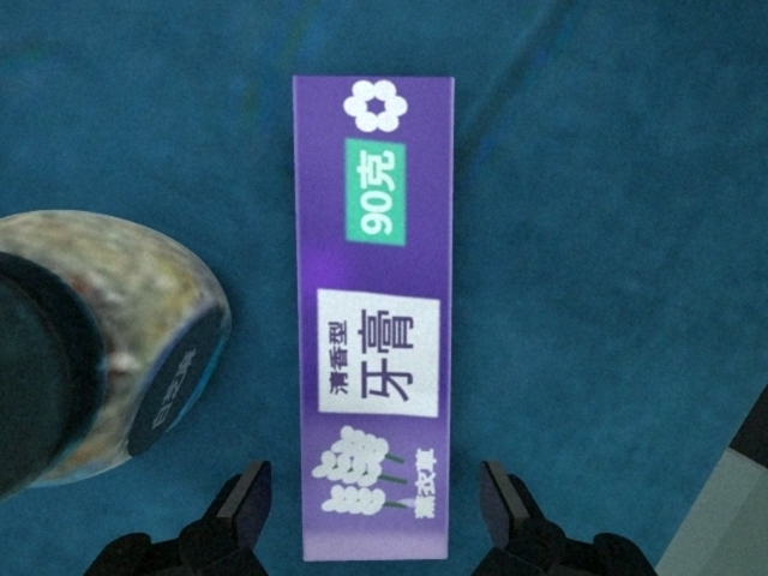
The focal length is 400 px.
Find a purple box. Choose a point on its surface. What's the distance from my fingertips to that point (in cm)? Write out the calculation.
Where the fingertips would meet: at (375, 473), depth ~ 16.8 cm
Purple box: at (359, 179), depth ~ 14.5 cm
Ahead = object depth - fingertip depth = 14.5 - 16.8 = -2.3 cm
Right of the fingertips ~ -0.6 cm
Down from the fingertips ~ -11.9 cm
Straight-line distance = sqrt(ahead**2 + right**2 + down**2) = sqrt((-2.3)**2 + (-0.6)**2 + (-11.9)**2) = 12.1 cm
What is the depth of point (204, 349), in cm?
16.2
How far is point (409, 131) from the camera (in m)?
0.144
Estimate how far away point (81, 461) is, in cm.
11.9
